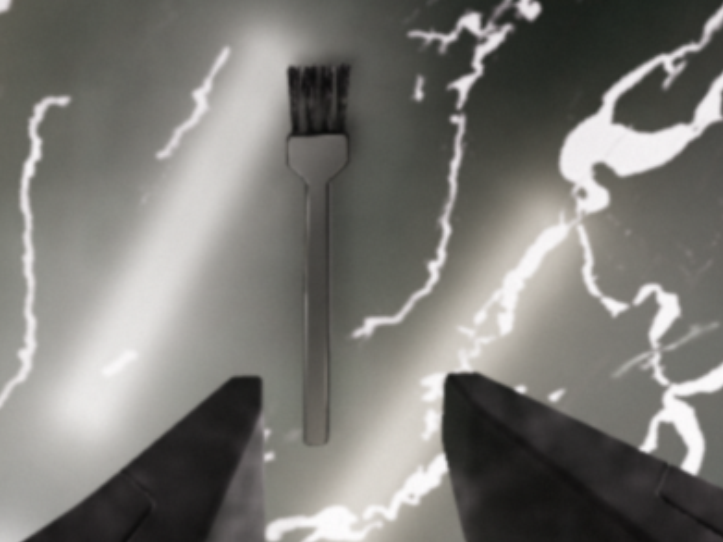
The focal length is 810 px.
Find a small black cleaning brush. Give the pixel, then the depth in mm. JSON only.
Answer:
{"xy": [328, 160], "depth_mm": 159}

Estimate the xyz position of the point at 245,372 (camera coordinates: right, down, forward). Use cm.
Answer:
(-2.6, 2.2, 17.4)

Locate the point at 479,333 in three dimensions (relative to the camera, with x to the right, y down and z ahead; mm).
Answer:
(24, 14, 181)

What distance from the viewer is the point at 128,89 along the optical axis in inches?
5.96

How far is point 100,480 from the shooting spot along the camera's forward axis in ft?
0.578

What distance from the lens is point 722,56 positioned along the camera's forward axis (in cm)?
17.1

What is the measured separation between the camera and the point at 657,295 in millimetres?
185

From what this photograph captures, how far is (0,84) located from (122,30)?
1.02 inches

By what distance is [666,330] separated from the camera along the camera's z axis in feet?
0.616

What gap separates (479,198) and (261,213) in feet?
0.146

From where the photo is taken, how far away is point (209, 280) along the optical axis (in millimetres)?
166

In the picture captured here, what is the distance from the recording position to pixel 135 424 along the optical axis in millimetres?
173

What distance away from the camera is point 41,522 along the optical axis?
6.97 inches
